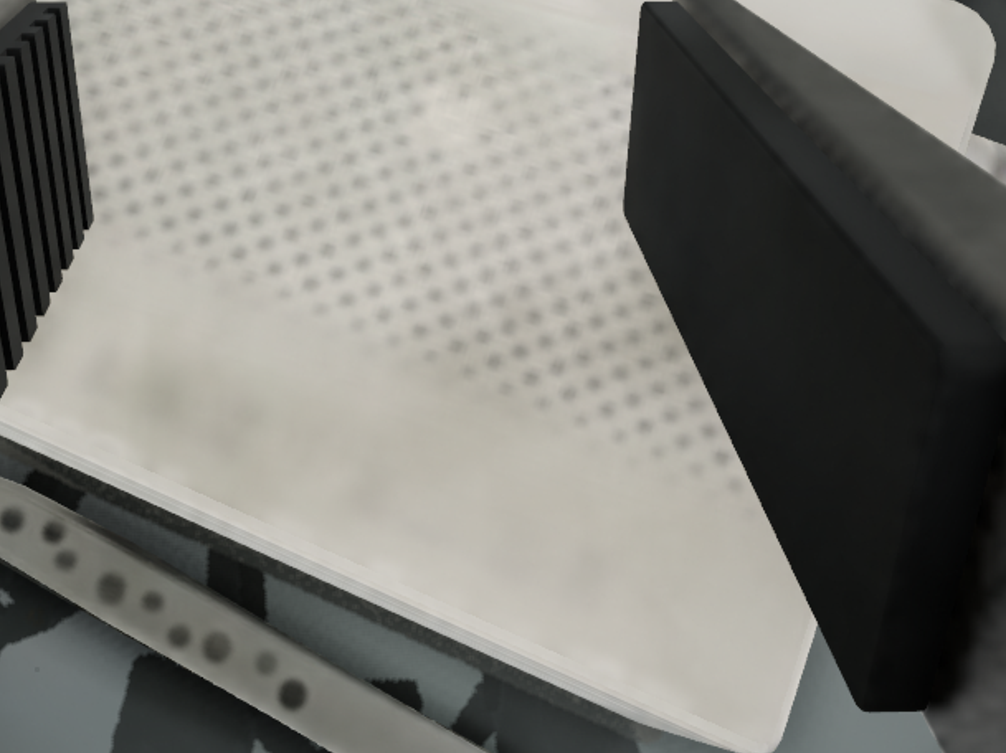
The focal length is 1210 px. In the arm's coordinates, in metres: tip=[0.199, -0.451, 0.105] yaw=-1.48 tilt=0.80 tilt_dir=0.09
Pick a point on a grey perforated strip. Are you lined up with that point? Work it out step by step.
Grey perforated strip: pixel (207, 649)
Where the gripper would land if lowered vertically: (364, 259)
Gap right in the image ≈ -0.020 m
Gap up in the image ≈ -0.045 m
Image right, in the arm's axes = (cos(yaw), sin(yaw)) = (cos(-1.48), sin(-1.48)) = (0.091, -0.996)
Image up, in the arm's axes = (-sin(yaw), cos(yaw)) = (0.996, 0.091)
Move = gap right × image right + gap up × image up = -0.020 × (0.091, -0.996) + (-0.045) × (0.996, 0.091) = (-0.047, 0.016) m
Goal = tip + move = (0.199, -0.451) + (-0.047, 0.016) = (0.152, -0.435) m
Length of the move = √((-0.047)² + 0.016²) = 0.050 m
Lined up (within 0.02 m)? 0.050 ≥ 0.02, so no
